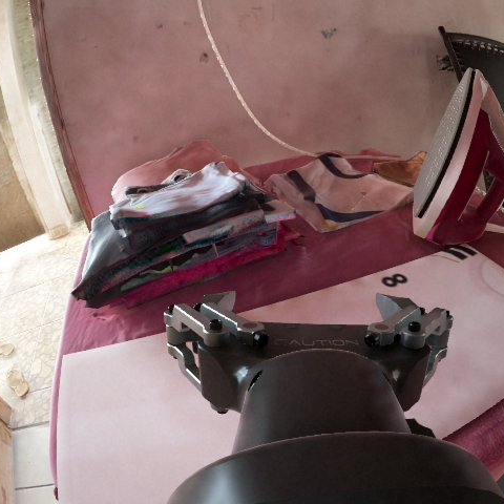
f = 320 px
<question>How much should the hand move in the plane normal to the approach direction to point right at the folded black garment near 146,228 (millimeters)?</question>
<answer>It's 157 millimeters left and 43 millimeters up in the gripper's frame.</answer>
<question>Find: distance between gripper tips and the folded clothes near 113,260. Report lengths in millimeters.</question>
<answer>205 millimeters in a straight line.</answer>
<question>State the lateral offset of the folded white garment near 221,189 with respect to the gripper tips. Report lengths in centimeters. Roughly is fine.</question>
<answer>It comes to 10 centimeters left.</answer>
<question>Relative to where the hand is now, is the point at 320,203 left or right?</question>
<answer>It's right for the point at 320,203.</answer>
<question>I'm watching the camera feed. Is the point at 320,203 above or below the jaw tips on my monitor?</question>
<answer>In the image, the point at 320,203 is above the jaw tips.</answer>
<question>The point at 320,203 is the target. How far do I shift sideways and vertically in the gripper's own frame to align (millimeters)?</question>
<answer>To center the point at 320,203 on the tool axis, the gripper moves 30 millimeters right and 64 millimeters up.</answer>
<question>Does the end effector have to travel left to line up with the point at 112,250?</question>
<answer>Yep</answer>
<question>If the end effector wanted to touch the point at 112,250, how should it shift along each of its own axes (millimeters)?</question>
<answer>The hand-frame displacement from the fingertips to the point at 112,250 is 205 millimeters left, 19 millimeters up and 76 millimeters forward.</answer>
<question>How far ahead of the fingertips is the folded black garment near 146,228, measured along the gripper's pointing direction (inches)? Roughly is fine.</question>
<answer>3 inches along the approach axis.</answer>
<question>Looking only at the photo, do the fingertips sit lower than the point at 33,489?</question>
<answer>Nope.</answer>
